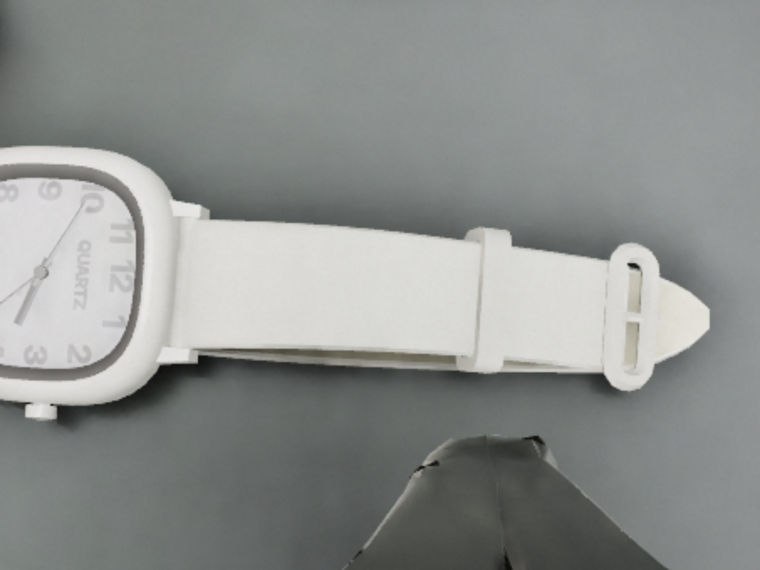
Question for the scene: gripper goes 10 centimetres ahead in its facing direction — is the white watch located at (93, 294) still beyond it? no
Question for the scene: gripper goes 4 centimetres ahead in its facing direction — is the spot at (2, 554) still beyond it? yes
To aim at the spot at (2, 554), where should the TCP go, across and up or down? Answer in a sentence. Shift 6.4 centimetres to the left and 6.1 centimetres down.
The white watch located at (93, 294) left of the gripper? yes
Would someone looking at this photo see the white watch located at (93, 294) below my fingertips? No.
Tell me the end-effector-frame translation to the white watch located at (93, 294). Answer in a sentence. The fingertips will meet the white watch located at (93, 294) after a gripper-frame move of 4.8 centimetres to the left, 2.2 centimetres down and 7.9 centimetres forward.
